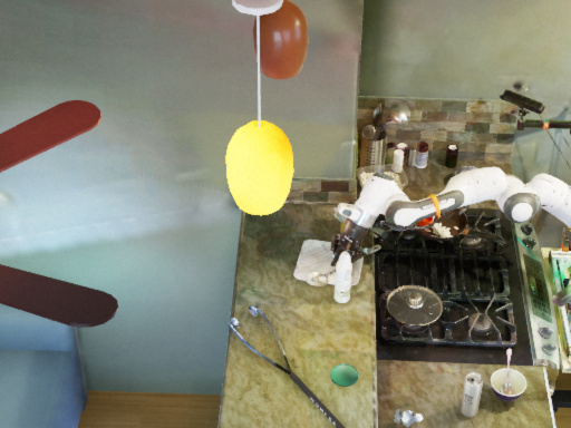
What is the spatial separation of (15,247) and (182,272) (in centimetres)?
64.1

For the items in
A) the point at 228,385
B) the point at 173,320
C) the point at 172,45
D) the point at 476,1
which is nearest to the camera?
the point at 228,385

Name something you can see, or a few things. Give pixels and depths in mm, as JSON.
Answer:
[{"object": "glass lid", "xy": [423, 299], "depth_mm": 3833}, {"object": "steel utensil holder", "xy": [371, 155], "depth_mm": 4400}, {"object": "tall drink can", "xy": [468, 402], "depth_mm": 3511}, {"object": "metal spoon", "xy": [315, 281], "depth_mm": 3758}, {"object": "small bowl", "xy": [501, 379], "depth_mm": 3638}, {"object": "stove grate", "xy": [494, 217], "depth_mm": 4244}]

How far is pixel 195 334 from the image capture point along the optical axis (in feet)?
14.97

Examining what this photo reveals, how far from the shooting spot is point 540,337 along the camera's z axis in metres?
3.83

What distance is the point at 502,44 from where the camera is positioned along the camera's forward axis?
420.5 cm

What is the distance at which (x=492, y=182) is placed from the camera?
3664 millimetres

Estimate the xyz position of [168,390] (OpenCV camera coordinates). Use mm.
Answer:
(-496, 752, 4796)

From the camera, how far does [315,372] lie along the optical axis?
347.6 cm

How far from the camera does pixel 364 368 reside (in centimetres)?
349.2

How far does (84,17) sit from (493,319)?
170.6 cm

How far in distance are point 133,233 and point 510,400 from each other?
152.5 centimetres

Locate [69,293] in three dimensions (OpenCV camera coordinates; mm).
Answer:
(-398, 147, 2080)

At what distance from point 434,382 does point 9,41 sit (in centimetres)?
177.7

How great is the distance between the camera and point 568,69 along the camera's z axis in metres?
4.27

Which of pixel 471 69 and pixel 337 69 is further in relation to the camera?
pixel 471 69

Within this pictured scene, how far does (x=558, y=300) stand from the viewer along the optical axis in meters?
3.34
